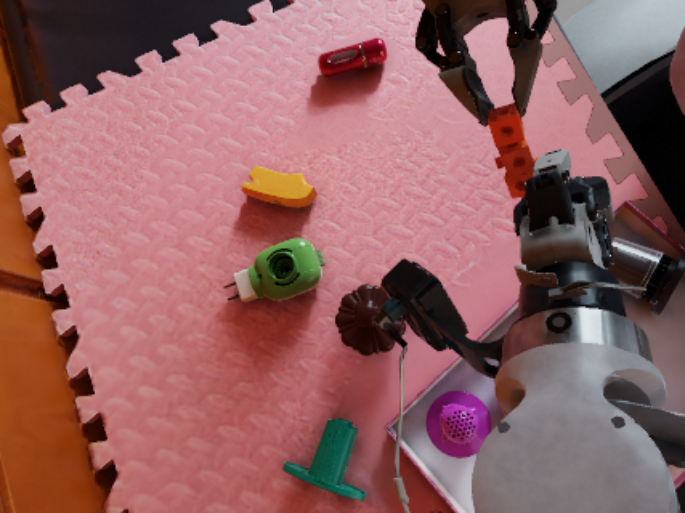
[request] depth check: the surface at (262, 135) vs the surface at (510, 121), which is farther
[reply] That's the surface at (262, 135).
[request] Between the red perfume atomizer at (339, 56) and the teal dough extruder plunger at (324, 473), which is at greater depth?
[reply] the red perfume atomizer
[request] The surface at (438, 141) is it farther from camera than the clear cup black filter at (661, 287)?
[reply] Yes
[request] Could you estimate how far the surface at (158, 153) is from the camera (centimetres)?
[reply] 64.4 centimeters from the camera.
[request] Work out how far the surface at (639, 196) is from the camera's viewpoint. (in centimetres)
[reply] That's 55.7 centimeters.
